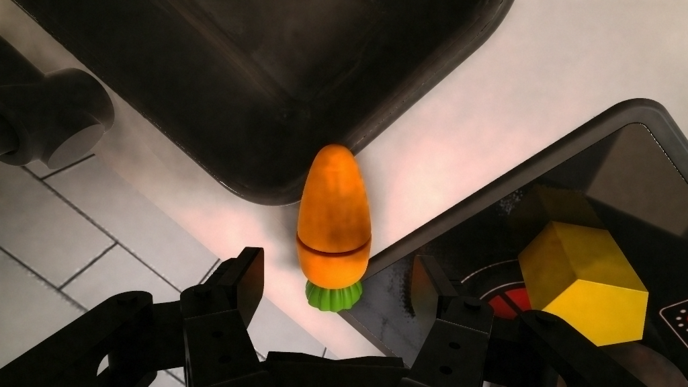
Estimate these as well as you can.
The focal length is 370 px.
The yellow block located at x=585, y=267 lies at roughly 0.144m from the camera.
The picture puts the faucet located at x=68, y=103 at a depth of 0.176m.
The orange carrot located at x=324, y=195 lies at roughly 0.159m from the camera.
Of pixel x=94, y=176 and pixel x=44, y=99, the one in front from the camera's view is pixel x=44, y=99.
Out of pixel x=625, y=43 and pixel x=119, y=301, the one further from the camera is pixel x=625, y=43.
